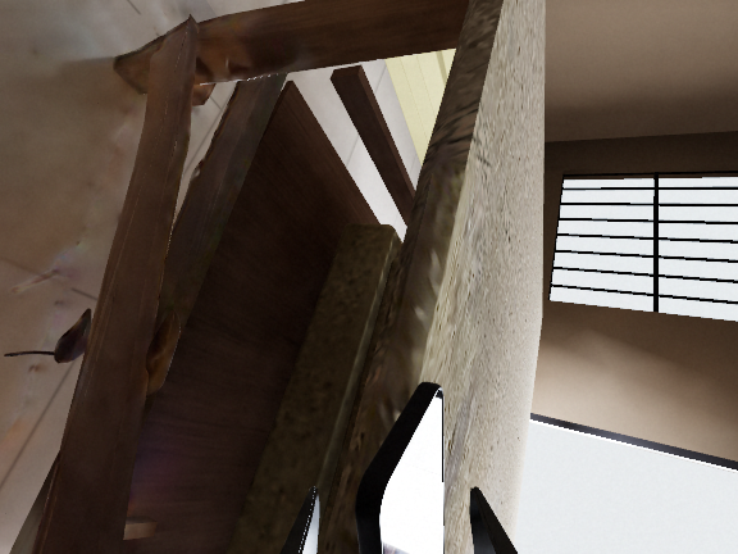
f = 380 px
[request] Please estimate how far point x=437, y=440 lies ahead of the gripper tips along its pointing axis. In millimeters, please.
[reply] 60
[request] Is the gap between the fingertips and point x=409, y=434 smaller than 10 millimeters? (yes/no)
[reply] no
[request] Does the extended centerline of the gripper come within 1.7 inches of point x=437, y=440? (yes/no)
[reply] yes
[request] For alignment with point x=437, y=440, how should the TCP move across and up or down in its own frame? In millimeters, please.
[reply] right by 26; down by 18
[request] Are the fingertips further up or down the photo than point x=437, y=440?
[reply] down
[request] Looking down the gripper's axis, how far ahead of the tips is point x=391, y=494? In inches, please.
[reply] 0.3
